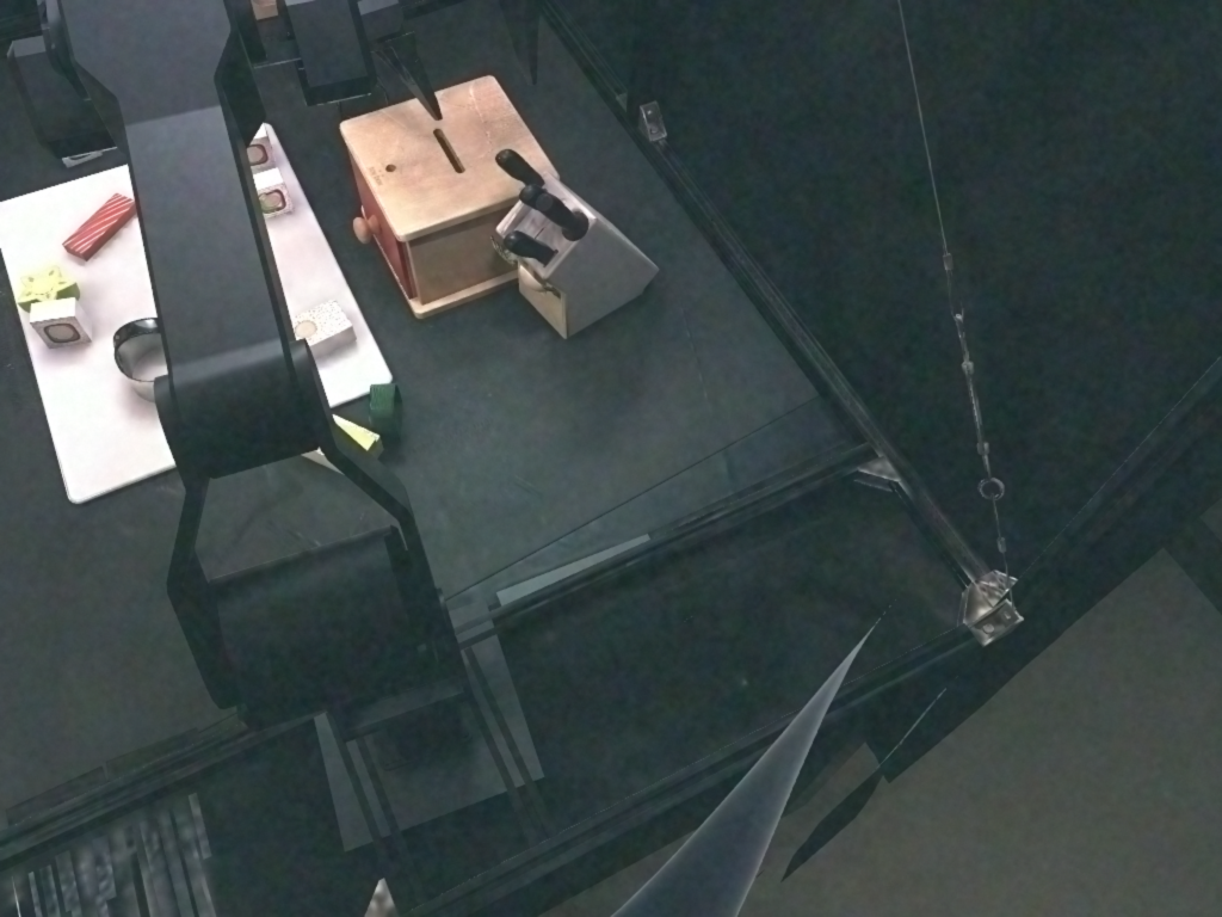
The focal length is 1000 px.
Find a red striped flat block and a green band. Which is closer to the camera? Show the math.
Red striped flat block: pixel (122, 213), depth ≈ 94.5 cm
Green band: pixel (383, 397), depth ≈ 82.1 cm
Compare the depths: 82.1 < 94.5
Answer: green band
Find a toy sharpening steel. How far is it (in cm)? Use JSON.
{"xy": [566, 220], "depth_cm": 77.5}
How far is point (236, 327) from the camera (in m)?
0.329
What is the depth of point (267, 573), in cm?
34.8
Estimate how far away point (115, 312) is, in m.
0.902
